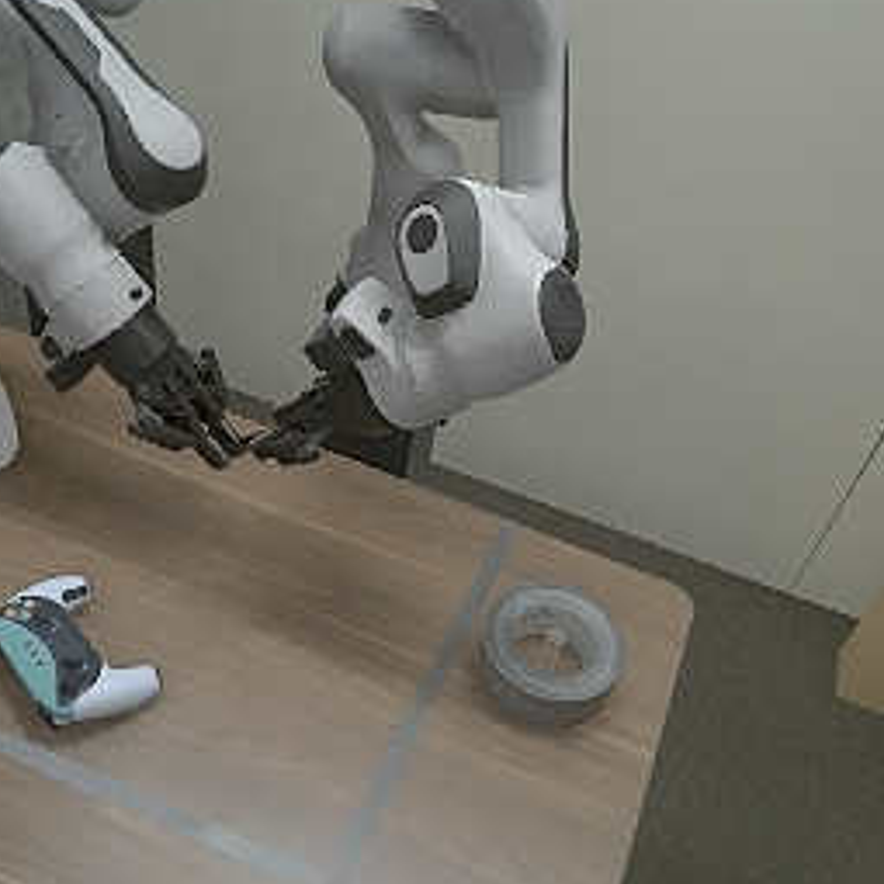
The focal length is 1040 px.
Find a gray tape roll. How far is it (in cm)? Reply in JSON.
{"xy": [507, 684], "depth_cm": 96.6}
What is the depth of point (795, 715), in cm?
209.0
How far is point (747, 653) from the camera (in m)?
2.187
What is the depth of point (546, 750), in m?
0.969
